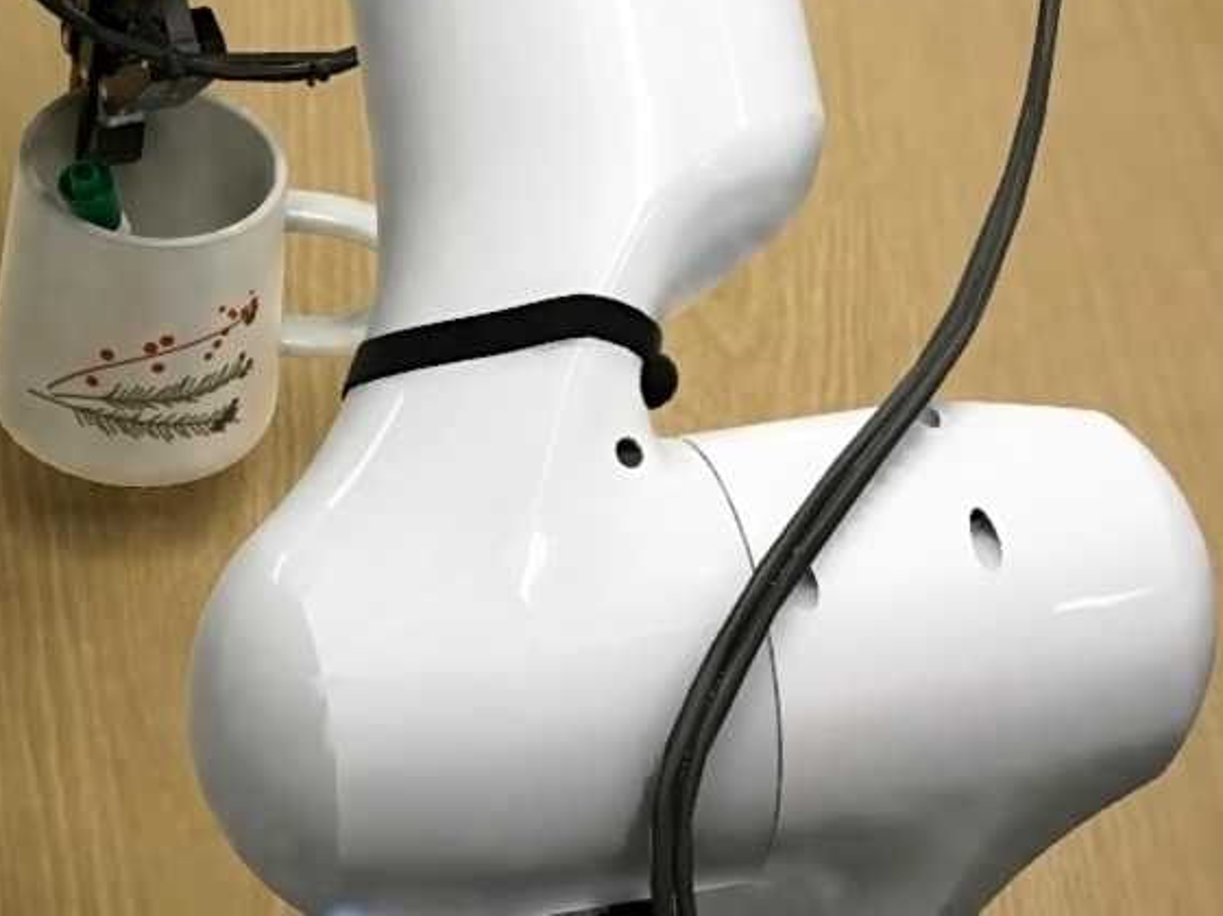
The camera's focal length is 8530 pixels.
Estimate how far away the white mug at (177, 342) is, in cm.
285.0
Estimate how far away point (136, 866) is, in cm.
275.9
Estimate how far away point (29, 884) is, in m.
2.751
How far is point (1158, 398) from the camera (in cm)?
295.5
